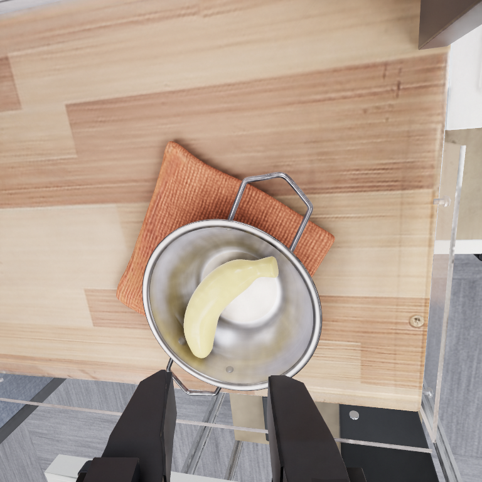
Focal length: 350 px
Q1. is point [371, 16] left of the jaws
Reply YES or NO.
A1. NO

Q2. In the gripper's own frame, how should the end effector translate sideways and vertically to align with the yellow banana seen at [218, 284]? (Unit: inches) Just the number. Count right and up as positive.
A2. (-0.2, 0.6)

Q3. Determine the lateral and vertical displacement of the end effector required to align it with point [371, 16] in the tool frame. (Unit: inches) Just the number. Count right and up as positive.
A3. (2.6, 5.7)

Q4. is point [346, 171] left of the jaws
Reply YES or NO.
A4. NO

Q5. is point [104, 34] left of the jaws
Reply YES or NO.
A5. YES

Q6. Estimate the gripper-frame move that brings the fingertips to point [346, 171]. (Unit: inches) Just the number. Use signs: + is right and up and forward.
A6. (2.5, 3.0, 3.1)

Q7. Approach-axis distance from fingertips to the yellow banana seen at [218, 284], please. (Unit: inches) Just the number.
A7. 2.5

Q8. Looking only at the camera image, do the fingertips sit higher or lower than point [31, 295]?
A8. lower

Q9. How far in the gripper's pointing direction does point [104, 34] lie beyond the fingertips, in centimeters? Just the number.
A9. 11.0

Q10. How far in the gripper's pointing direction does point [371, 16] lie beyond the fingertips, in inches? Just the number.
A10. 3.1

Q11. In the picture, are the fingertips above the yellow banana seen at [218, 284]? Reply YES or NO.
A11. NO

